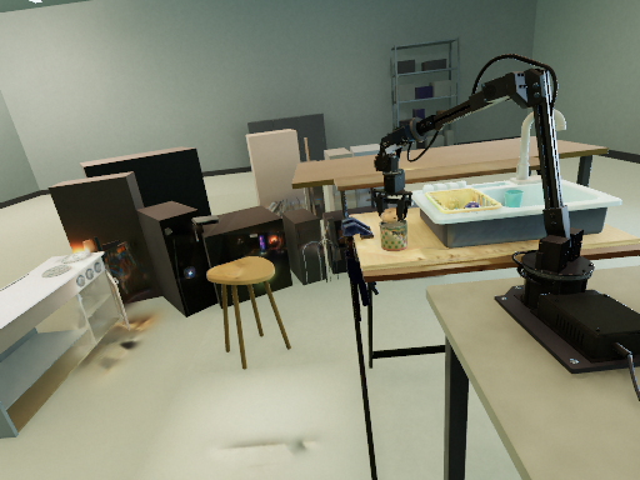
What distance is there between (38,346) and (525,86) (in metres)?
2.230

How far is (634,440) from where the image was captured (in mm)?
376

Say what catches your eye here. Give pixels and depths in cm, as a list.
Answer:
- stool (250, 270): 156.8 cm
- yellow dish rack (455, 199): 91.0 cm
- faucet spout (524, 145): 93.7 cm
- can (389, 244): 83.7 cm

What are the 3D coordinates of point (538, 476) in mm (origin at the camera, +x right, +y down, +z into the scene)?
(212, 231, 353)

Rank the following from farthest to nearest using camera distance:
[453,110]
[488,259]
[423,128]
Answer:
[488,259] → [423,128] → [453,110]

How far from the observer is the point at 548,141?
541mm

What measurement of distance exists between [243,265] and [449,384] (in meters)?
1.118

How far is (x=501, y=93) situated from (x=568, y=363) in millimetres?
385

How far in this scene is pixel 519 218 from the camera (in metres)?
0.785

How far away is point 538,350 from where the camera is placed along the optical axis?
1.690ft

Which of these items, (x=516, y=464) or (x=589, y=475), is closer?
(x=589, y=475)

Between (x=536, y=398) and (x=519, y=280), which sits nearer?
(x=536, y=398)

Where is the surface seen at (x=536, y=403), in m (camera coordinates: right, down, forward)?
(0.259, 0.195, 0.433)

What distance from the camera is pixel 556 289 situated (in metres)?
0.556

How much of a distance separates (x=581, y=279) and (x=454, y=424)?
1.232 ft

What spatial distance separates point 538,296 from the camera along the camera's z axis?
583 mm

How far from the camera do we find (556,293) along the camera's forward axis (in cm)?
55.8

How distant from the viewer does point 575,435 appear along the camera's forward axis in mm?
389
